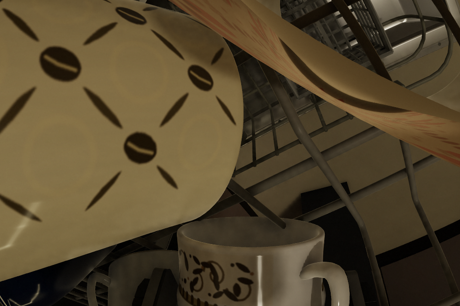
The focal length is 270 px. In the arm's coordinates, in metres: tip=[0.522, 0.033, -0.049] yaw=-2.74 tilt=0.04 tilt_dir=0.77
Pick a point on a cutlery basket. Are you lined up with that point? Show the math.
Cutlery basket: at (307, 4)
Spot straight below the gripper: (259, 226)
Error right in the picture ≈ 0.038 m
Error up in the picture ≈ 0.112 m
Picture right, in the arm's axes = (cos(yaw), sin(yaw)) = (cos(-2.74), sin(-2.74)) = (-0.920, -0.391)
Picture up, in the arm's axes = (-sin(yaw), cos(yaw)) = (0.391, -0.920)
Move = error right * picture right + error up * picture up = 0.038 * (-0.920, -0.391) + 0.112 * (0.391, -0.920) = (0.009, -0.118) m
Goal = tip + move = (0.522, 0.033) + (0.009, -0.118) = (0.531, -0.085) m
Length of the move = sqrt(0.009^2 + (-0.118)^2) = 0.118 m
Lined up (within 0.02 m)? 0.118 >= 0.02, so no
